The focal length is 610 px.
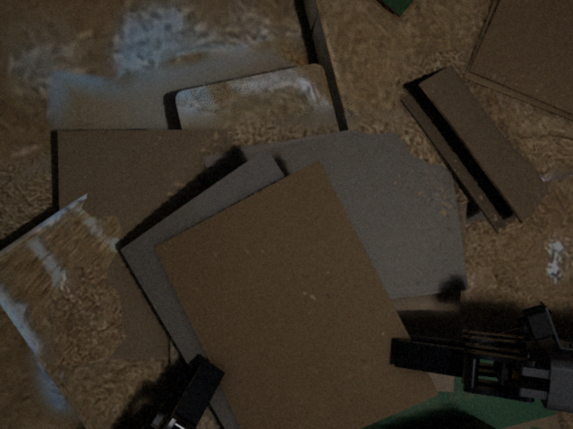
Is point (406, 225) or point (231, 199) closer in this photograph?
point (231, 199)

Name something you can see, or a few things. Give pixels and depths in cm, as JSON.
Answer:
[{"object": "cardboard sheet", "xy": [151, 276], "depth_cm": 59.5}, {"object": "rounded rectangular block", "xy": [254, 113], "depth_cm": 66.3}]

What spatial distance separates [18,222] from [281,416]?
0.373m

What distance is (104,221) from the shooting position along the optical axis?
0.639m

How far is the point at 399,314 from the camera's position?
25.84 inches

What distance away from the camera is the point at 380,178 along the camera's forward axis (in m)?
0.655

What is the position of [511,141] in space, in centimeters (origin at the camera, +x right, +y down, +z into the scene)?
(25.1, -8.1, 67.8)

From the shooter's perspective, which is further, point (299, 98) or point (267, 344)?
point (299, 98)

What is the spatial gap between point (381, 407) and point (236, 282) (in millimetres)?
172

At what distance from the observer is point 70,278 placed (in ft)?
2.070

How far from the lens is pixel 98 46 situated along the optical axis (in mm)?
722

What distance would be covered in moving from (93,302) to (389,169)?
1.121 feet

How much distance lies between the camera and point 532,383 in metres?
0.491

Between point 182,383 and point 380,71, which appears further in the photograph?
point 380,71

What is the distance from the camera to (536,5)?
0.680 meters

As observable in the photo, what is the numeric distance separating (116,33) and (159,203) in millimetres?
230

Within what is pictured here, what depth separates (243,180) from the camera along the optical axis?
0.567m

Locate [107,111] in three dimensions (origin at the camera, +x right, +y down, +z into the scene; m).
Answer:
(-0.210, -0.121, 0.716)
